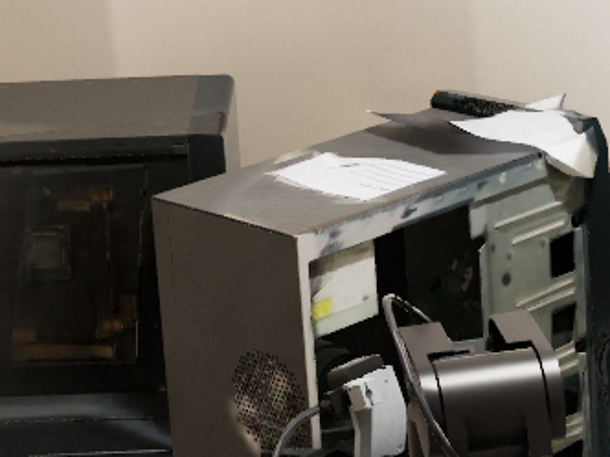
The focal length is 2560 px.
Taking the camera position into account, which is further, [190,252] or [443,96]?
[443,96]

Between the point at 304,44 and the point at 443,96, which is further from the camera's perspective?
the point at 304,44

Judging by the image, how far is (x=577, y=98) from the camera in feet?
8.164

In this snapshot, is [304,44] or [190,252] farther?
[304,44]

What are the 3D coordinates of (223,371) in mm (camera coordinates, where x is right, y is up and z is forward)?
(-67, -117, 2097)

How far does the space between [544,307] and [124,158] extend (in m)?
0.505

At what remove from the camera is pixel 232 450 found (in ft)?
6.941

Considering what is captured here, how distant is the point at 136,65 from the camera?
8.576ft

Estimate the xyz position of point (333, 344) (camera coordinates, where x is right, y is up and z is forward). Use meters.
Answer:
(0.024, -0.098, 2.177)

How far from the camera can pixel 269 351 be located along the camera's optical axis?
204.6cm

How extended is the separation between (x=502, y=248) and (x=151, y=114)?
404 mm

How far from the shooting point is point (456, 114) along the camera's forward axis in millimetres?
2300

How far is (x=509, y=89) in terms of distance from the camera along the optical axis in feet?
8.220

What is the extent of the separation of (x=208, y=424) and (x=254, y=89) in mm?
548

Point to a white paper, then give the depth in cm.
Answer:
[585, 153], 220.3 cm

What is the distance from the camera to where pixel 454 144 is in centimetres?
220.8

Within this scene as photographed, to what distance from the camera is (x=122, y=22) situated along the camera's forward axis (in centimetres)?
260.1

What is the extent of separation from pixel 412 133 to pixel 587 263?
0.624ft
